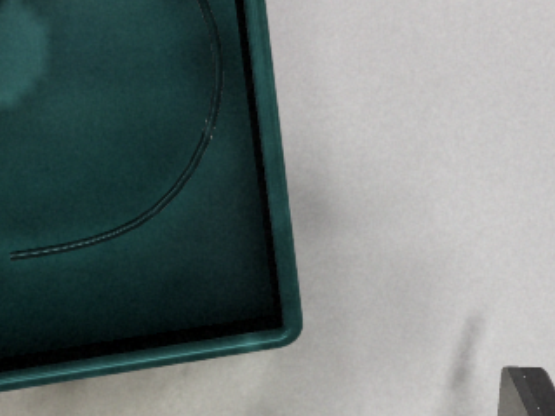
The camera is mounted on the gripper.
How far does the spot at (129, 192) lie from the point of view of this shot?
(1) 456 millimeters
(2) 204 millimeters
(3) 305 millimeters
3
So how far away from us is the spot at (253, 211) in this picture?
(1) 311 millimeters
(2) 607 millimeters
1
I'd like the distance from the camera to the spot at (82, 319).
(1) 145 millimeters
(2) 314 millimeters
(3) 31 millimeters
(4) 67 millimeters
2
Checking: how far is the spot at (200, 303) from my camera right now?
(1) 316 millimeters
(2) 186 millimeters
1
Is the separation between the spot at (60, 315) and the camera under 190 millimeters?
(1) No
(2) Yes
1
Depth of the spot at (147, 148) from the viewer?
(1) 302 millimeters
(2) 154 millimeters
(3) 40 millimeters
(4) 79 millimeters
1
What's the distance to the spot at (200, 307) from the camera position?
(1) 317 millimeters
(2) 504 millimeters
1
How distant is the spot at (129, 192) from the spot at (253, 211)?
(1) 54 millimeters
(2) 30 millimeters
2
